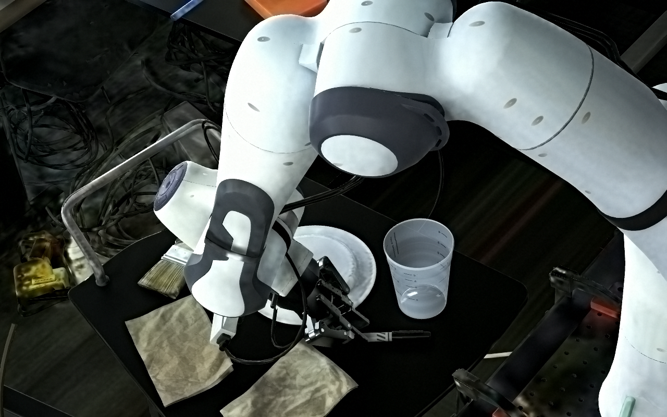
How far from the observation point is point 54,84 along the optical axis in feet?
10.17

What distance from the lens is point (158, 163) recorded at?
10.049ft

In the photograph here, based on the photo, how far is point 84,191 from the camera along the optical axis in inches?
71.99

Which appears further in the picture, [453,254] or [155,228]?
[155,228]

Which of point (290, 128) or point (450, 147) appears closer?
point (290, 128)

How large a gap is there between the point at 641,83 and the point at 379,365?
2.156ft

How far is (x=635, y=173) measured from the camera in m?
1.10

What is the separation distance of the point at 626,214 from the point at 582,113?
4.60 inches

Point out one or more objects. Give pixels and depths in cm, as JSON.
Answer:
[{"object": "beige rectangular sheet", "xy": [161, 345], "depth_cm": 171.3}, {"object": "clear plastic cup", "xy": [423, 297], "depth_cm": 167.1}]

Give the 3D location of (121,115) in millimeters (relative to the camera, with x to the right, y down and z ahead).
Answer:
(-538, -236, 3213)

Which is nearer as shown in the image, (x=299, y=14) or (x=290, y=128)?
(x=290, y=128)

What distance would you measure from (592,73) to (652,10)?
2.37 metres

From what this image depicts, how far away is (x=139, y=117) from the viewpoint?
320.0 cm

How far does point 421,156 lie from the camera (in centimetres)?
108.7

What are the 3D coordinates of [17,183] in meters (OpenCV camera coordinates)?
(-0.709, -0.056, 2.849)

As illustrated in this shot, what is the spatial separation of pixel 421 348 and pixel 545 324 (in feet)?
0.58

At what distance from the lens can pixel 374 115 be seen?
3.436 feet

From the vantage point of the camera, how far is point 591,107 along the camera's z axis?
107.2cm
